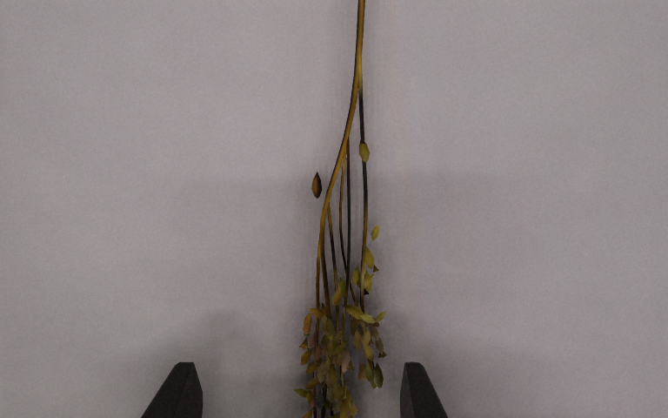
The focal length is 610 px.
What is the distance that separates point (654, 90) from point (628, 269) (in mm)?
41

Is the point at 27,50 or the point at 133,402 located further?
the point at 133,402

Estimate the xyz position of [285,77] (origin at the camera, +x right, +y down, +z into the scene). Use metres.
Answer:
(-0.010, -0.027, 0.127)

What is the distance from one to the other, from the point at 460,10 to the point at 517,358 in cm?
8.2

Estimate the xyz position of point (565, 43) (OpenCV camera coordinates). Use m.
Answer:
(0.048, -0.034, 0.124)

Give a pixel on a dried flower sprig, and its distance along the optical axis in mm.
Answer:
[330,340], 137 mm

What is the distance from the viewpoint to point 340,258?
0.139 metres

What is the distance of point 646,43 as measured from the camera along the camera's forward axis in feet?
0.407

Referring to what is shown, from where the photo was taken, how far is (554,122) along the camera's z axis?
0.424 feet

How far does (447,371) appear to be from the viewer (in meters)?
0.148

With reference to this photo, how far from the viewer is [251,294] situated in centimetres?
14.2

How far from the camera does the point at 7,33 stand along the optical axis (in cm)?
12.4

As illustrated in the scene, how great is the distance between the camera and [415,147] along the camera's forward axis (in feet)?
0.430

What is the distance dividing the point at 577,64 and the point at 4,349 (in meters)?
0.147

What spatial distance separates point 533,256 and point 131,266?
9.2 cm

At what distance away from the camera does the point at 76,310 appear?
14.3cm

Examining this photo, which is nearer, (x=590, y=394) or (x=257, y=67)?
(x=257, y=67)
